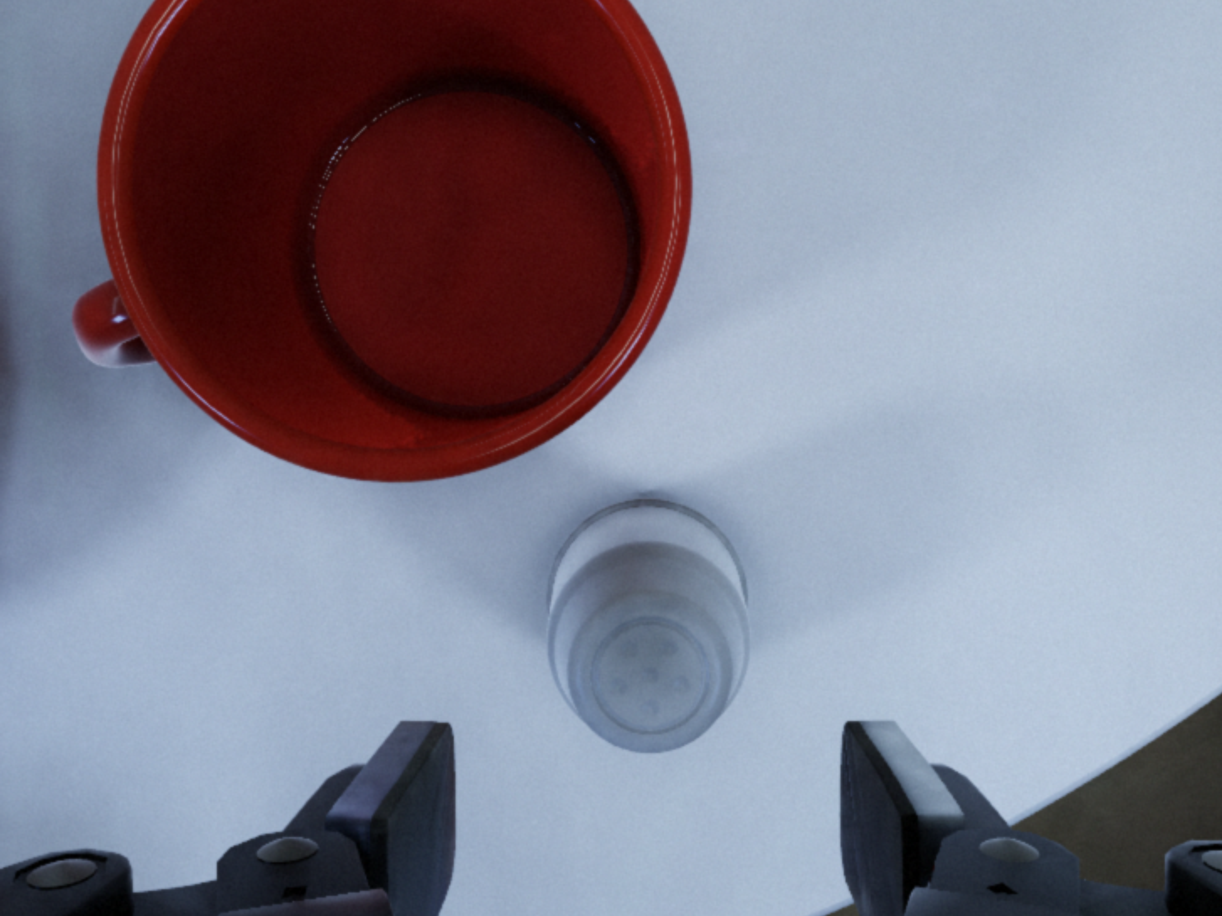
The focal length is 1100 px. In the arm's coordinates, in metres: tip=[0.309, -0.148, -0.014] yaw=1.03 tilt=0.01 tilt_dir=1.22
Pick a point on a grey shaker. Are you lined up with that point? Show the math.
Grey shaker: pixel (653, 562)
Going straight down, the gripper lands at: (647, 710)
Offset right in the picture ≈ 0.001 m
Offset up in the picture ≈ 0.022 m
Picture right, in the arm's axes = (cos(yaw), sin(yaw)) = (cos(1.03), sin(1.03)) = (0.515, 0.857)
Picture up, in the arm's axes = (-sin(yaw), cos(yaw)) = (-0.857, 0.515)
Move = offset right × picture right + offset up × picture up = 0.001 × (0.515, 0.857) + 0.022 × (-0.857, 0.515) = (-0.018, 0.012) m
Goal = tip + move = (0.309, -0.148) + (-0.018, 0.012) = (0.291, -0.136) m
Distance to move = √((-0.018)² + 0.012²) = 0.022 m
Lined up (within 0.02 m)? 0.022 ≥ 0.02, so no
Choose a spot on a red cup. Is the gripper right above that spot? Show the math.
Red cup: pixel (409, 321)
Going straight down, the gripper lands at: (647, 710)
Offset right in the picture ≈ -0.053 m
Offset up in the picture ≈ 0.069 m
Picture right, in the arm's axes = (cos(yaw), sin(yaw)) = (cos(1.03), sin(1.03)) = (0.515, 0.857)
Picture up, in the arm's axes = (-sin(yaw), cos(yaw)) = (-0.857, 0.515)
Move = offset right × picture right + offset up × picture up = -0.053 × (0.515, 0.857) + 0.069 × (-0.857, 0.515) = (-0.086, -0.010) m
Goal = tip + move = (0.309, -0.148) + (-0.086, -0.010) = (0.223, -0.158) m
Distance to move = √((-0.086)² + (-0.010)²) = 0.087 m
Lined up (within 0.02 m)? 0.087 ≥ 0.02, so no
